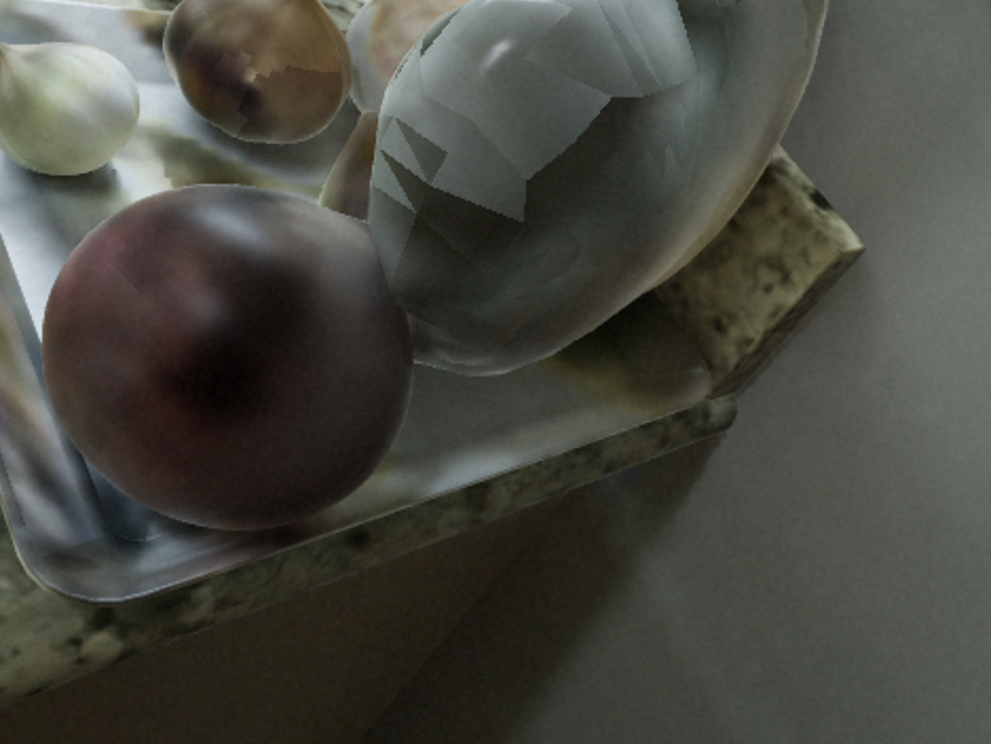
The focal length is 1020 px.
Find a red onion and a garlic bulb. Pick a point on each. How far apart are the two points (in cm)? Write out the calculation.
Red onion: at (172, 356), depth ≈ 24.7 cm
Garlic bulb: at (75, 113), depth ≈ 34.1 cm
Difference in the image plane ≈ 10.8 cm
Depth difference = 34.1 - 24.7 = 9.4 cm
Total distance = √(difference in the image plane² + depth difference²) = √(10.8² + 9.4²) = 14.3 cm
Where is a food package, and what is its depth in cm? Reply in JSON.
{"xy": [508, 189], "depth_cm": 24.8}
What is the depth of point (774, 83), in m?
0.35
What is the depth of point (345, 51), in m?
0.42
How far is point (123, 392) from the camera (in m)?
0.25
